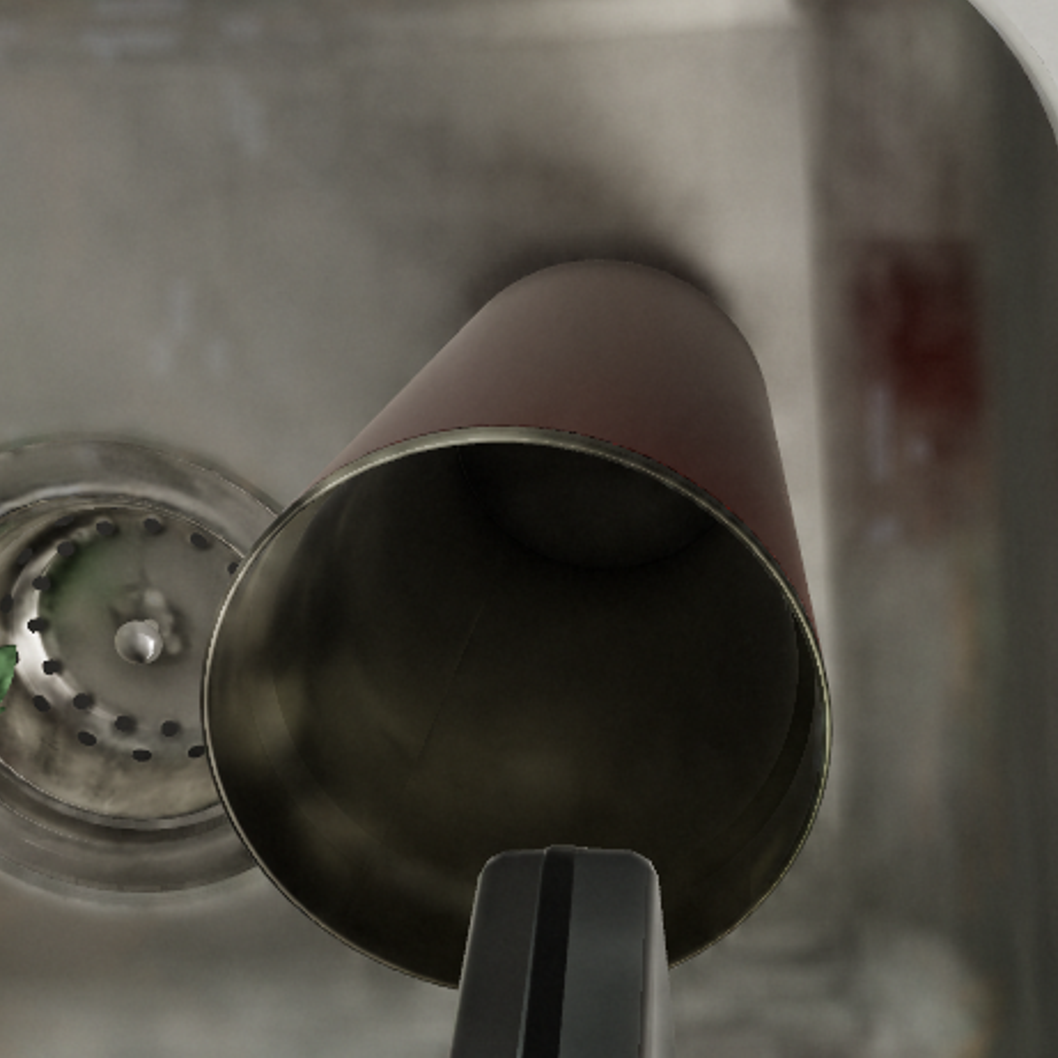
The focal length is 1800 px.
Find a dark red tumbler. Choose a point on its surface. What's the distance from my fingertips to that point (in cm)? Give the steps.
Where the fingertips would meet: pixel (580, 970), depth: about 11.1 cm
Dark red tumbler: pixel (632, 531), depth: about 38.0 cm
Ahead = object depth - fingertip depth = 38.0 - 11.1 = 26.9 cm
Right of the fingertips: about -1.3 cm
Down from the fingertips: about -2.3 cm
Total distance = sqrt(ahead^2 + right^2 + down^2) = sqrt(26.9^2 + (-1.3)^2 + (-2.3)^2) = 27.0 cm
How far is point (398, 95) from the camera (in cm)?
35.6
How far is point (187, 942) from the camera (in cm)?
42.5
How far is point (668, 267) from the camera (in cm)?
37.0
